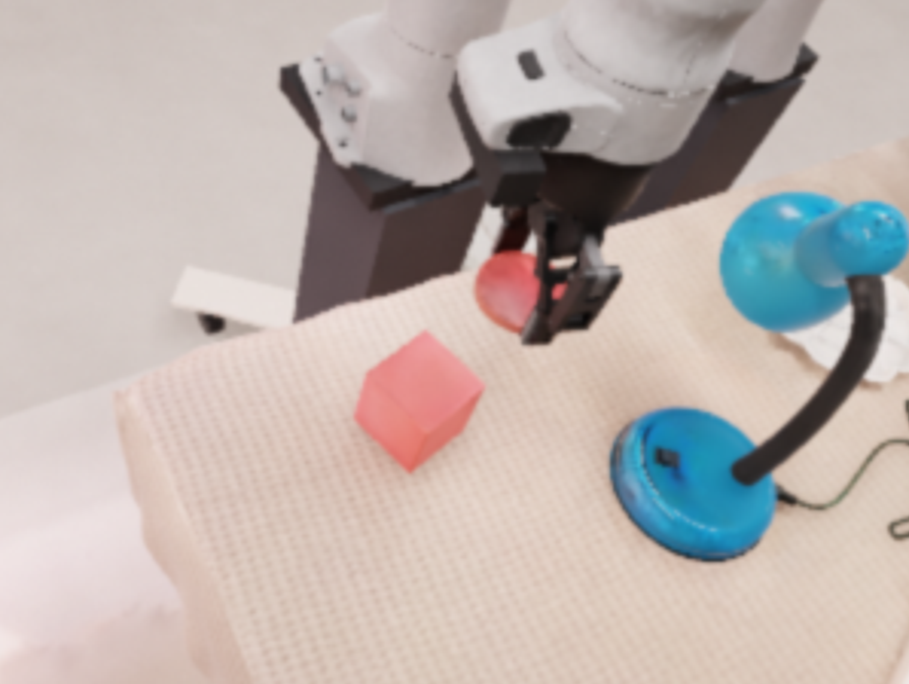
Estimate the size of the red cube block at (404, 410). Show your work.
Physical span: about 9.7 cm
Edge pixels: (375, 441), (457, 358)
Apparent span = sqrt((457 - 375)^2 + (441 - 358)^2) = 117 px
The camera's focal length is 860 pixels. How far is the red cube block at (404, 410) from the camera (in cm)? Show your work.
Distance = focal length * physical span / apparent span = 860 * 9.7 / 117 = 71.3 cm
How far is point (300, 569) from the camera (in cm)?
66.5
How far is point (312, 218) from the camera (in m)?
1.041
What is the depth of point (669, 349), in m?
0.835
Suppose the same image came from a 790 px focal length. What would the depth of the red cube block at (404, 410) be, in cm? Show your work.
Distance = focal length * physical span / apparent span = 790 * 9.7 / 117 = 65.5 cm
